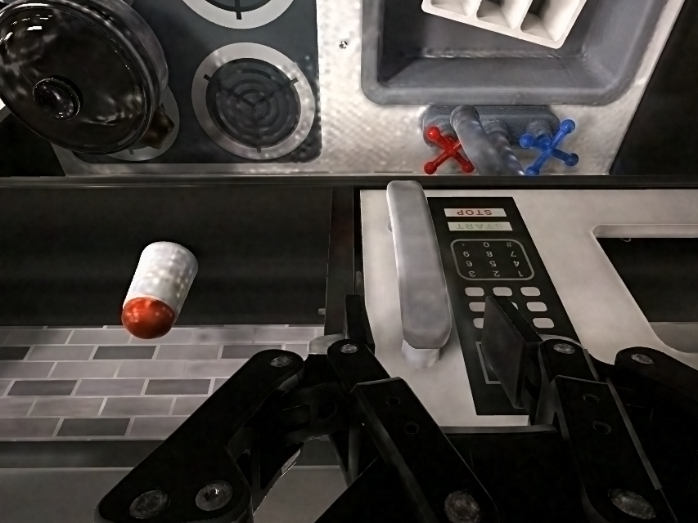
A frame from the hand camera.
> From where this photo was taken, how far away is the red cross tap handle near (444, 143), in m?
0.413 meters
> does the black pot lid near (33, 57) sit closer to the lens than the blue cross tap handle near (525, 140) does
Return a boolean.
True
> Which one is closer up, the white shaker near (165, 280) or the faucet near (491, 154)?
The white shaker
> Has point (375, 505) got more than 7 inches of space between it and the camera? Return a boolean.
False
